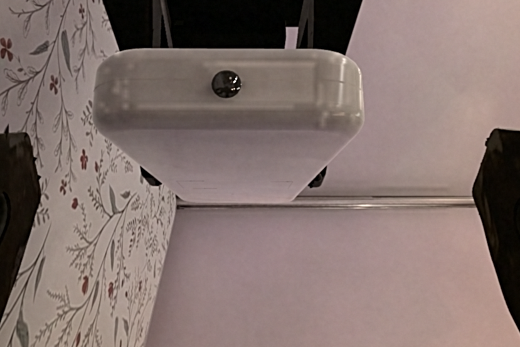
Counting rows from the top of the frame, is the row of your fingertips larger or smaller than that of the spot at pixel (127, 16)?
larger
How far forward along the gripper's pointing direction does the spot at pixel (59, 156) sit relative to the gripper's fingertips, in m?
0.206m
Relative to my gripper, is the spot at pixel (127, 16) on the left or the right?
left
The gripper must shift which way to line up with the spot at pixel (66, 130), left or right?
left
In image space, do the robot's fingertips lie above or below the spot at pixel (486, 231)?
above
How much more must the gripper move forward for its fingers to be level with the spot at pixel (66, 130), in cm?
22.6cm
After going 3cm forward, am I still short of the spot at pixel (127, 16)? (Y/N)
Y
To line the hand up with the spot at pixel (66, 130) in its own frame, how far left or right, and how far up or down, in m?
left: 0.135m, then down: 0.099m
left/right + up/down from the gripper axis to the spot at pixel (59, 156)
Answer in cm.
left: 13.5cm, then down: 11.1cm
